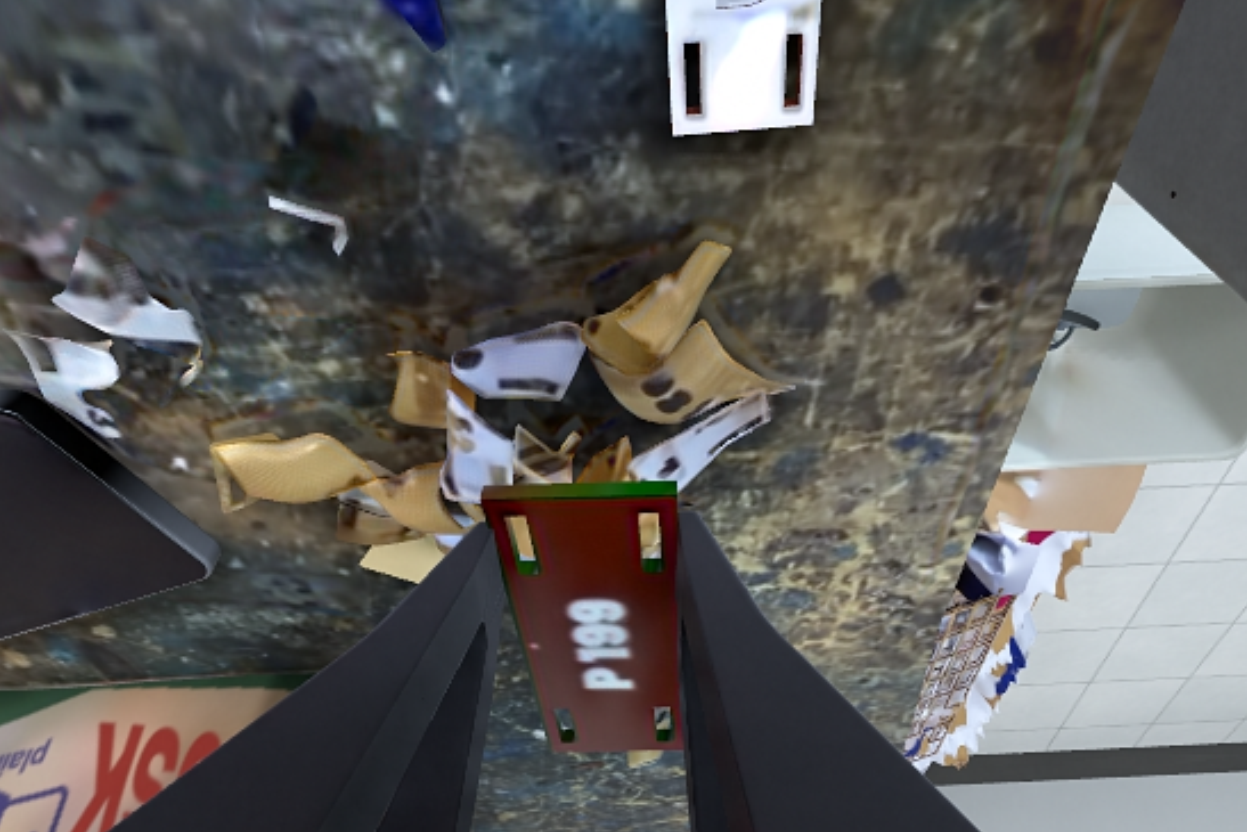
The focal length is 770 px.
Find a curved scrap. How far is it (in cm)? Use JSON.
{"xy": [108, 308], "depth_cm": 17.4}
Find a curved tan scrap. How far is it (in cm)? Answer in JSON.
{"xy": [682, 374], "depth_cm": 18.6}
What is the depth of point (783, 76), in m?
0.151
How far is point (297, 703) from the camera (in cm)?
7.4
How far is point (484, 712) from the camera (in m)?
0.110
